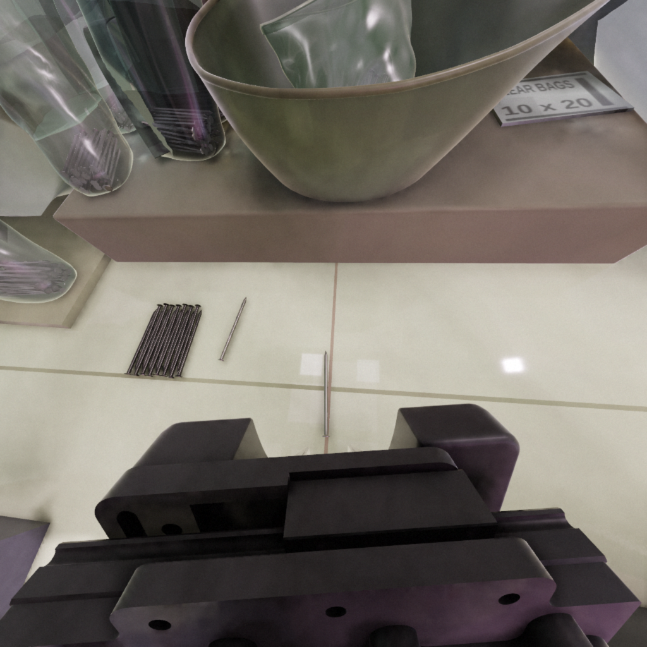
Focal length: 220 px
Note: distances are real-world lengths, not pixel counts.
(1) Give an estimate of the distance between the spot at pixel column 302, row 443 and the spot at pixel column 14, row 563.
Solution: 216 mm
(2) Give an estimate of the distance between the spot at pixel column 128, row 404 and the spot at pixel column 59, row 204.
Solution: 351 mm
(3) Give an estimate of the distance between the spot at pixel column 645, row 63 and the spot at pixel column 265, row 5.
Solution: 408 mm
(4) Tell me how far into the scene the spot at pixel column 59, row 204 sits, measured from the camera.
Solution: 328 mm
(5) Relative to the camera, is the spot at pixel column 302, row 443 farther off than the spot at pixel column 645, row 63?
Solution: no
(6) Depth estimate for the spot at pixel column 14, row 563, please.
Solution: 156 mm
